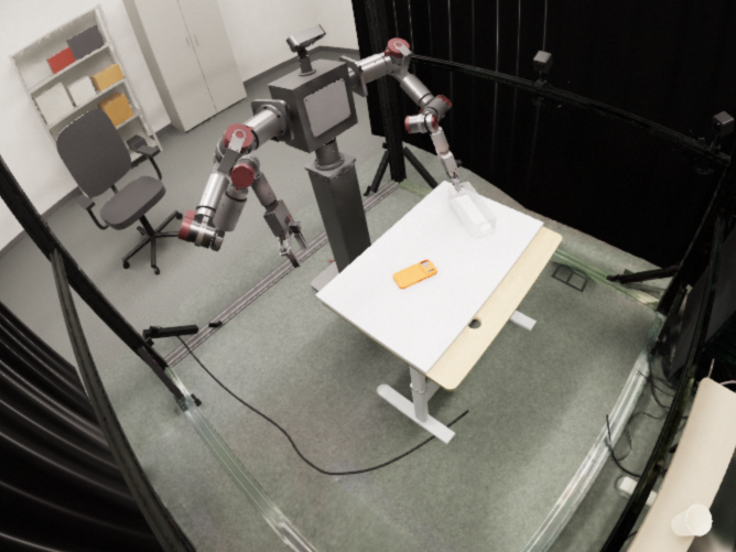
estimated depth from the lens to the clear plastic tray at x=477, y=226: 144 centimetres.
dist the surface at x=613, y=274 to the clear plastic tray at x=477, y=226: 120 centimetres.
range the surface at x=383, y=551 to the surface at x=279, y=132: 168 centimetres.
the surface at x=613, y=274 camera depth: 203 centimetres.
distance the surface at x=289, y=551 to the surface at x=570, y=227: 238 centimetres.
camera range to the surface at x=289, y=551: 139 centimetres.
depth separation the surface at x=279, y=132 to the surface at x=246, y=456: 35 centimetres.
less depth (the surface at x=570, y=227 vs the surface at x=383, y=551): The surface at x=383, y=551.
